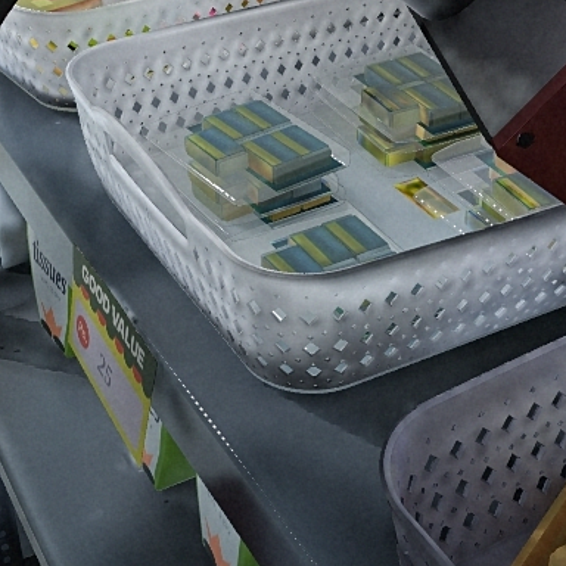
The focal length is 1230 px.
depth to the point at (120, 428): 61.2 centimeters
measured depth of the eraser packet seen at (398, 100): 68.5 centimeters
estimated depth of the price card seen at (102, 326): 61.2 centimeters
